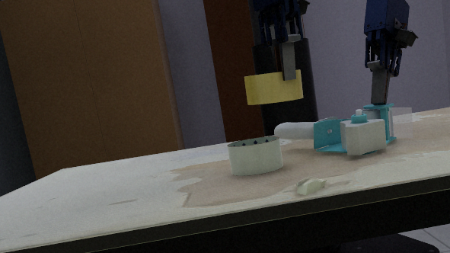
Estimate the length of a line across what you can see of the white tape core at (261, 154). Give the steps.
True size ≈ 7.8 cm
Edge pixels: (229, 160), (280, 152)
Size in pixels = sqrt((280 - 229)^2 + (160 - 152)^2) = 52 px
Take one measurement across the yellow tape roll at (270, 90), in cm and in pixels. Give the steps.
True size ≈ 9.4 cm
Edge pixels: (245, 91), (302, 84)
Size in pixels = sqrt((302 - 245)^2 + (91 - 84)^2) = 57 px
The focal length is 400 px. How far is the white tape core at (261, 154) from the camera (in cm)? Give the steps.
Depth = focal length * true size / size in pixels = 400 * 7.8 / 52 = 60.0 cm
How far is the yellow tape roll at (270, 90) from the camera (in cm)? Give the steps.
Depth = focal length * true size / size in pixels = 400 * 9.4 / 57 = 66.0 cm
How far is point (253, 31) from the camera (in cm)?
106.3
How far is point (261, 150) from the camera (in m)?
0.572
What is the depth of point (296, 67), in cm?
102.9
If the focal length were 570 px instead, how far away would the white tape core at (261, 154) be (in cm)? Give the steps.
Depth = focal length * true size / size in pixels = 570 * 7.8 / 52 = 85.5 cm
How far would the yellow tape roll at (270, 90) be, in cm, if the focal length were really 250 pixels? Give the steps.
Depth = focal length * true size / size in pixels = 250 * 9.4 / 57 = 41.2 cm
